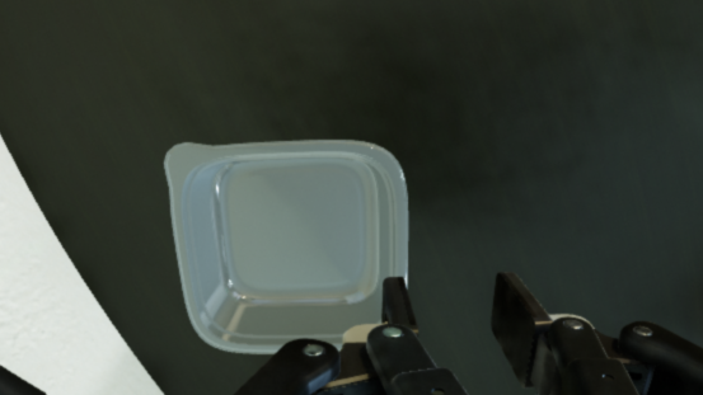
<question>How far do the arm's fingertips sit from the spot at pixel (x=567, y=257)? A rough figure will do.</question>
<answer>Roughly 10 cm</answer>
<question>Before grasping the spot at pixel (x=403, y=161), what lateral and vertical alignment move is needed? A rough figure will do.</question>
<answer>1 cm to the left, 3 cm up</answer>
<question>Give me the fingertip distance to the spot at pixel (x=103, y=85). A rough figure will do.</question>
<answer>Roughly 17 cm</answer>
<question>Along the viewing direction, how far away is the spot at pixel (x=403, y=161)? A rough figure will do.</question>
<answer>Roughly 22 cm</answer>
